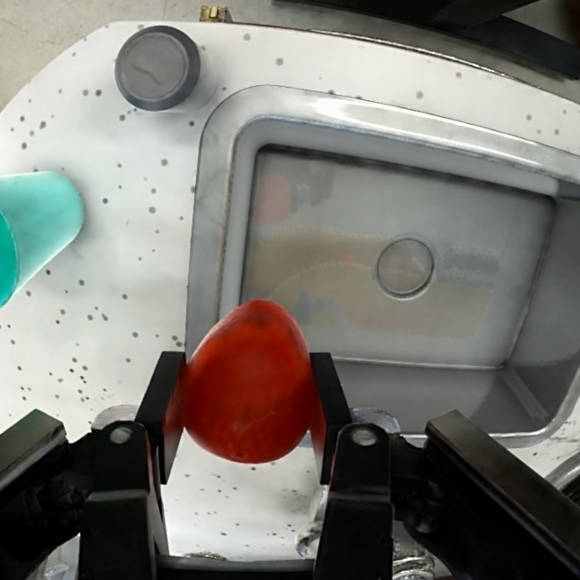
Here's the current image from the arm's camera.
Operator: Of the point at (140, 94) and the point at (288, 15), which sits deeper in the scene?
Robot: The point at (288, 15).
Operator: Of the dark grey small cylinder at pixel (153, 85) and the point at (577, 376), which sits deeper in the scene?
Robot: The point at (577, 376).
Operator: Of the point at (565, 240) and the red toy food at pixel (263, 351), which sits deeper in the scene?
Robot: The point at (565, 240).
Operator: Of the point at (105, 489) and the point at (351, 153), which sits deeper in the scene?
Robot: The point at (351, 153).
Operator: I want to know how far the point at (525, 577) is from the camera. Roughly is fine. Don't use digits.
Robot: Five centimetres.
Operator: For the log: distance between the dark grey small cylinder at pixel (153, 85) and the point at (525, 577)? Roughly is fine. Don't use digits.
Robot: Fifteen centimetres.
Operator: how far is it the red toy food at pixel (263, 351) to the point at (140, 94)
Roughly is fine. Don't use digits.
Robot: Eight centimetres.
